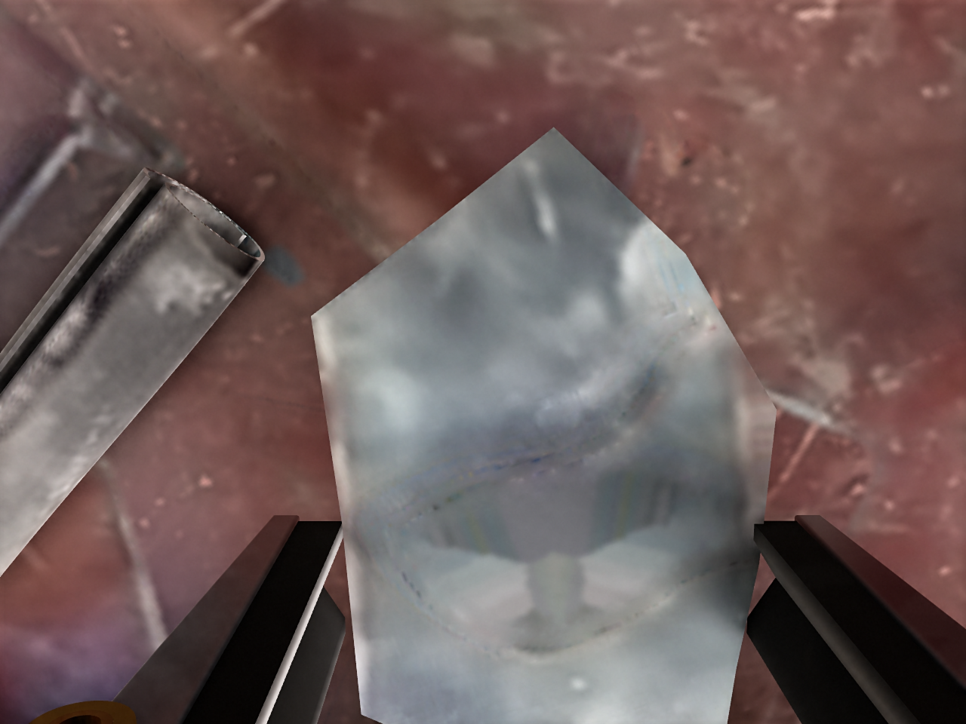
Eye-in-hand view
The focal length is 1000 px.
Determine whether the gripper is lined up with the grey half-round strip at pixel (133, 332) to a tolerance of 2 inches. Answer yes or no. no
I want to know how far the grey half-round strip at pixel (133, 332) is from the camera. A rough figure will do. By my estimate, the grey half-round strip at pixel (133, 332) is 7 inches from the camera.
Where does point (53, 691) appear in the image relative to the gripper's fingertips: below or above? Point (53, 691) appears below the gripper's fingertips in the image.
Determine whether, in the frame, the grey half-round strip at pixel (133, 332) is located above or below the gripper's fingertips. The grey half-round strip at pixel (133, 332) appears above the gripper's fingertips in the frame.
